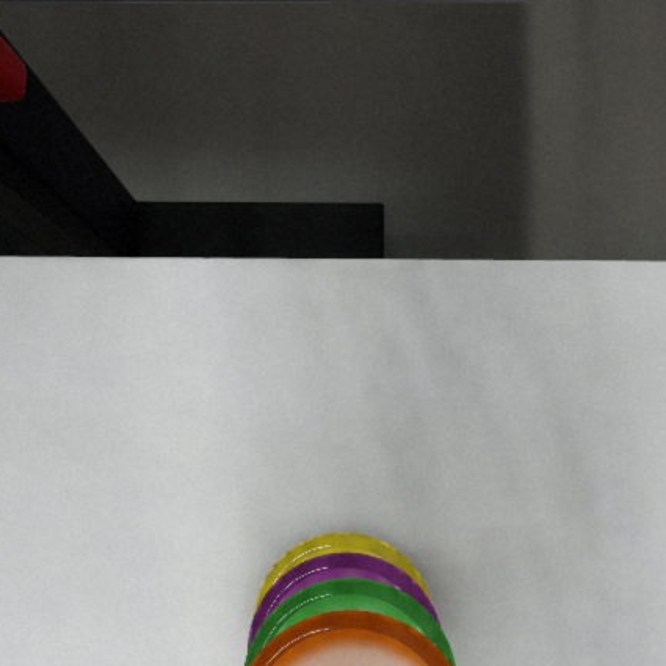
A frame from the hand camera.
Q1. When you look at this photo, can you tell me which of the two, the spot at pixel <307, 494> or the spot at pixel <124, 126>, is positioned farther away from the camera that took it?
A1. spot at pixel <124, 126>

Q2. Along the viewing direction, how far away is the spot at pixel <50, 528> in inches? Just the number.
A2. 10.9

Q3. Compute the depth of the spot at pixel <611, 171> in camera coordinates. (Unit: inches) Just the number.
A3. 36.8

Q4. closer one? the spot at pixel <367, 597> / the spot at pixel <144, 375>
A4. spot at pixel <367, 597>

Q5. How far back from the lens is the spot at pixel <663, 481> in inches? Just the number.
A5. 11.0

